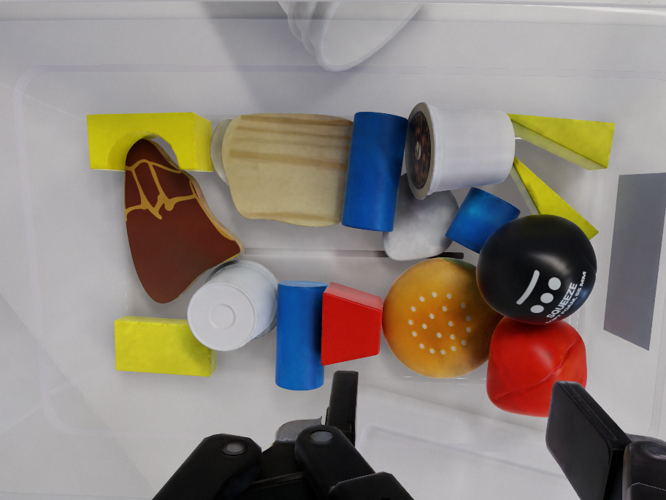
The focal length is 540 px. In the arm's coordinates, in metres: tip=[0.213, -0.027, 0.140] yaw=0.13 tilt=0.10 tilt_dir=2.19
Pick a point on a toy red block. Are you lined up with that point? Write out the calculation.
Toy red block: pixel (358, 314)
Spot straight below the gripper: (418, 306)
Error right in the picture ≈ -0.033 m
Error up in the picture ≈ -0.003 m
Picture right, in the arm's axes = (cos(yaw), sin(yaw)) = (cos(0.13), sin(0.13)) = (0.992, 0.130)
Picture up, in the arm's axes = (-sin(yaw), cos(yaw)) = (-0.130, 0.992)
Move = error right * picture right + error up * picture up = -0.033 * (0.992, 0.130) + (-0.003) * (-0.130, 0.992) = (-0.032, -0.007) m
Goal = tip + move = (0.213, -0.027) + (-0.032, -0.007) = (0.181, -0.034) m
Length of the move = sqrt((-0.032)^2 + (-0.007)^2) = 0.033 m
Lined up (within 0.02 m)? 0.033 >= 0.02, so no
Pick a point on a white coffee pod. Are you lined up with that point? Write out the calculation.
White coffee pod: pixel (445, 160)
Spot straight below the gripper: (418, 306)
Error right in the picture ≈ 0.006 m
Error up in the picture ≈ 0.079 m
Picture right, in the arm's axes = (cos(yaw), sin(yaw)) = (cos(0.13), sin(0.13)) = (0.992, 0.130)
Picture up, in the arm's axes = (-sin(yaw), cos(yaw)) = (-0.130, 0.992)
Move = error right * picture right + error up * picture up = 0.006 * (0.992, 0.130) + 0.079 * (-0.130, 0.992) = (-0.004, 0.079) m
Goal = tip + move = (0.213, -0.027) + (-0.004, 0.079) = (0.209, 0.052) m
Length of the move = sqrt((-0.004)^2 + 0.079^2) = 0.079 m
Lined up (within 0.02 m)? 0.079 >= 0.02, so no
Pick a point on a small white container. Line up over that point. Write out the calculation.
Small white container: pixel (221, 316)
Spot straight below the gripper: (418, 306)
Error right in the picture ≈ -0.105 m
Error up in the picture ≈ -0.006 m
Picture right, in the arm's axes = (cos(yaw), sin(yaw)) = (cos(0.13), sin(0.13)) = (0.992, 0.130)
Picture up, in the arm's axes = (-sin(yaw), cos(yaw)) = (-0.130, 0.992)
Move = error right * picture right + error up * picture up = -0.105 * (0.992, 0.130) + (-0.006) * (-0.130, 0.992) = (-0.103, -0.020) m
Goal = tip + move = (0.213, -0.027) + (-0.103, -0.020) = (0.110, -0.047) m
Length of the move = sqrt((-0.103)^2 + (-0.020)^2) = 0.105 m
Lined up already (within 0.02 m)? 0.105 >= 0.02, so no
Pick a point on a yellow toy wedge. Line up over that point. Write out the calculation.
Yellow toy wedge: pixel (570, 142)
Spot straight below the gripper: (418, 306)
Error right in the picture ≈ 0.074 m
Error up in the picture ≈ 0.092 m
Picture right, in the arm's axes = (cos(yaw), sin(yaw)) = (cos(0.13), sin(0.13)) = (0.992, 0.130)
Picture up, in the arm's axes = (-sin(yaw), cos(yaw)) = (-0.130, 0.992)
Move = error right * picture right + error up * picture up = 0.074 * (0.992, 0.130) + 0.092 * (-0.130, 0.992) = (0.061, 0.101) m
Goal = tip + move = (0.213, -0.027) + (0.061, 0.101) = (0.274, 0.074) m
Length of the move = sqrt(0.061^2 + 0.101^2) = 0.118 m
Lined up already (within 0.02 m)? 0.118 >= 0.02, so no
